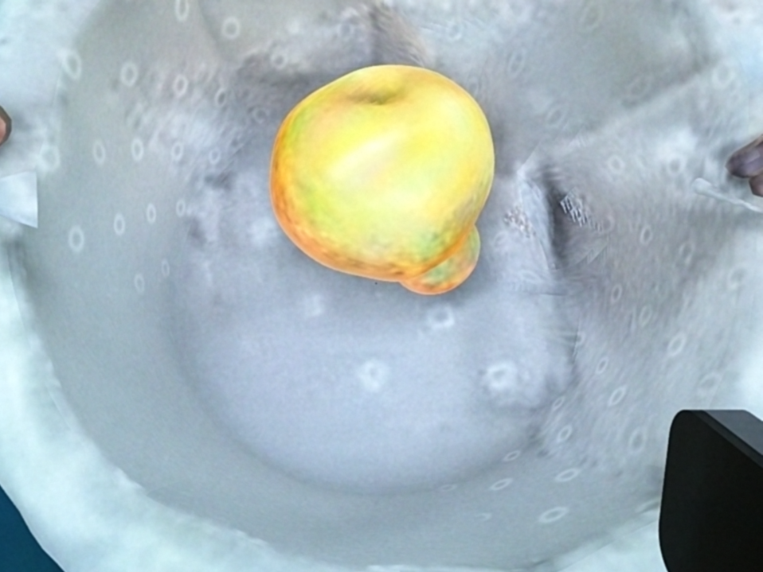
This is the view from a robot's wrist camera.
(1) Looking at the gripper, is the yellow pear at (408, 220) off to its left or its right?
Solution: I'd say right.
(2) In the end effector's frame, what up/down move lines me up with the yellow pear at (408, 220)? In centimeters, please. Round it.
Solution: Move the gripper 2 centimeters up.
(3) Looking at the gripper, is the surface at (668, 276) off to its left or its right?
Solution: I'd say right.
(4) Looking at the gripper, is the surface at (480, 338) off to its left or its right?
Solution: I'd say right.
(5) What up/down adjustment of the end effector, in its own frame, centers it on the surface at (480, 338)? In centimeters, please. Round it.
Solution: Move the gripper 3 centimeters down.
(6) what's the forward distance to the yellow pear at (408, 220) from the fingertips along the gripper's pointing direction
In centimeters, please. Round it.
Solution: Roughly 12 centimeters.
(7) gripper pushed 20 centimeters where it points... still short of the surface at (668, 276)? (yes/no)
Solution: no
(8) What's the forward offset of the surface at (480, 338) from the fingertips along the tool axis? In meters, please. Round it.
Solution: 0.16 meters along the approach axis.
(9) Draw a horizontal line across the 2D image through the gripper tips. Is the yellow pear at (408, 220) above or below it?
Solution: In the 2D image, the yellow pear at (408, 220) is above the gripper tips.
